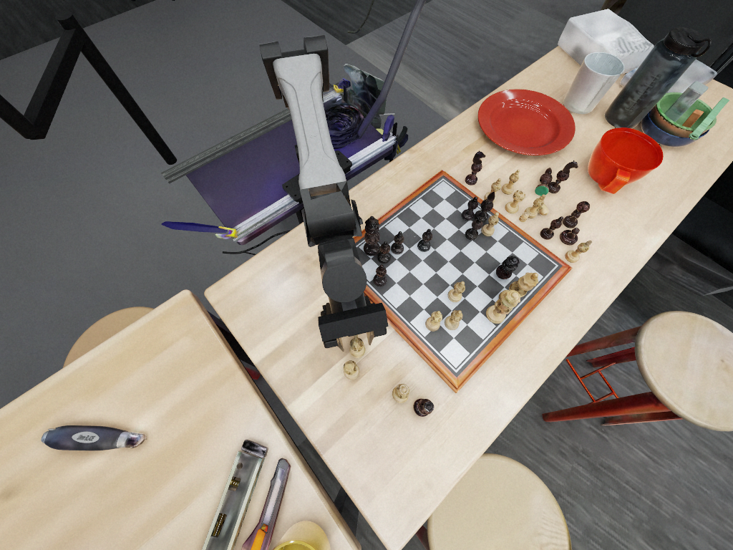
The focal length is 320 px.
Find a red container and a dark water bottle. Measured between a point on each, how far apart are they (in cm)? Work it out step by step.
Red container: pixel (631, 150), depth ≈ 79.9 cm
Dark water bottle: pixel (635, 92), depth ≈ 80.2 cm
Gap in the image plane ≈ 14.7 cm
Depth gap = 80.2 - 79.9 = 0.3 cm
Total distance = √(gap in the image plane² + depth gap²) = √(14.7² + 0.3²) = 14.7 cm
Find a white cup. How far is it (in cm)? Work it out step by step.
Location: (593, 71)
Edge pixels: (577, 71), (605, 93)
Span in the image = √((605 - 577)² + (93 - 71)²) = 36 px
True span ≈ 9.4 cm
Distance from the camera = focal length · true span / span in the image = 320 · 9.4 / 36 = 83.6 cm
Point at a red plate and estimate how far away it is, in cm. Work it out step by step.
Location: (549, 131)
Edge pixels: (478, 112), (574, 131)
Span in the image = √((574 - 478)² + (131 - 112)²) = 98 px
True span ≈ 25.5 cm
Distance from the camera = focal length · true span / span in the image = 320 · 25.5 / 98 = 83.3 cm
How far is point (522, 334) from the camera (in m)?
0.639
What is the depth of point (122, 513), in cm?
51.7
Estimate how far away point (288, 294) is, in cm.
67.9
